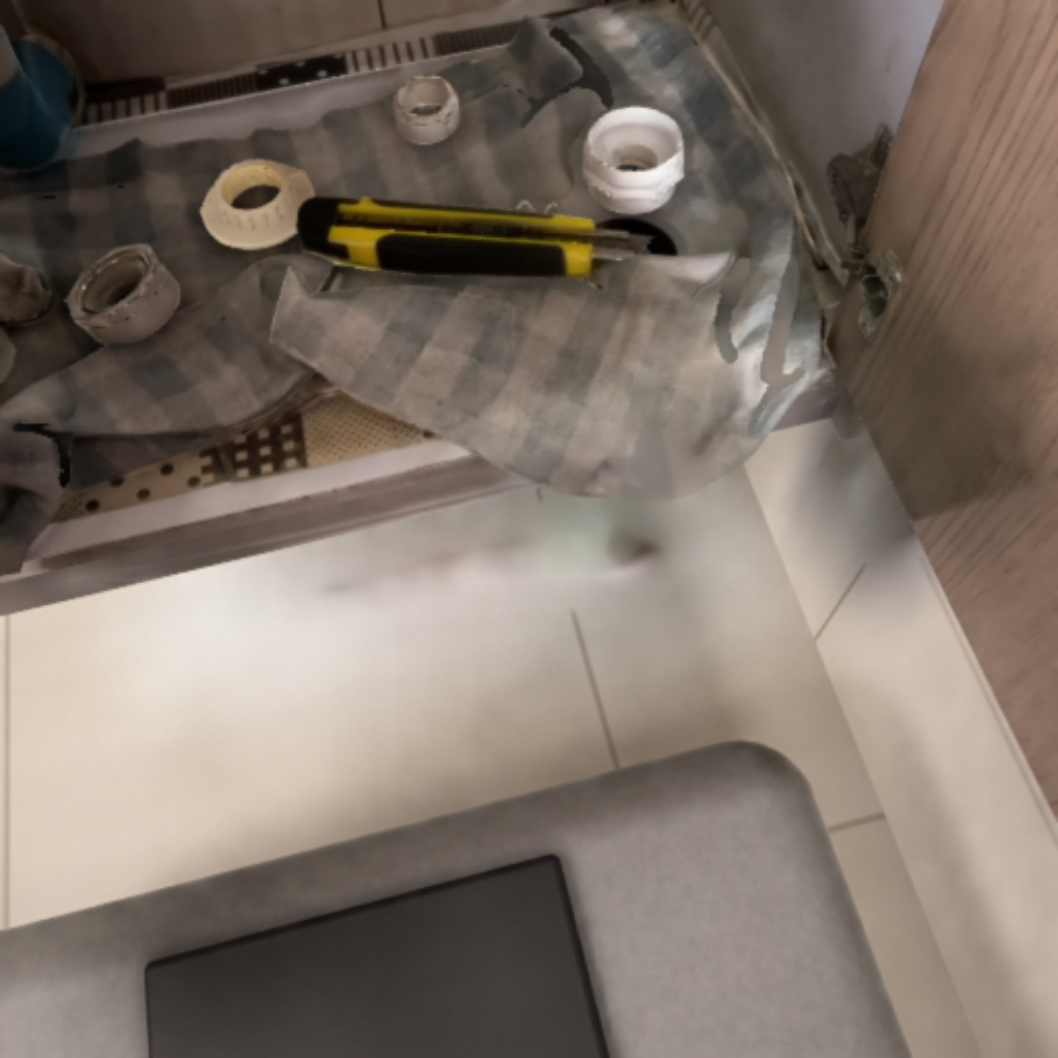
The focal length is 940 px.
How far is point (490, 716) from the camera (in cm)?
68.9
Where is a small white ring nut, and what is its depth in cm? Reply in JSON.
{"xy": [420, 94], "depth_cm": 51.5}
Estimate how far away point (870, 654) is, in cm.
60.3
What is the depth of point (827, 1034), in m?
0.42
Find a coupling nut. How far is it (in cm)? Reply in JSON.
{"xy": [129, 315], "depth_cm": 43.5}
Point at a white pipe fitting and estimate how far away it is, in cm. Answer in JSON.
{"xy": [637, 137], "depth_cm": 47.8}
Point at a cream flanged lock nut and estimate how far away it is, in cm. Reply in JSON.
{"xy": [279, 220], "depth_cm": 47.9}
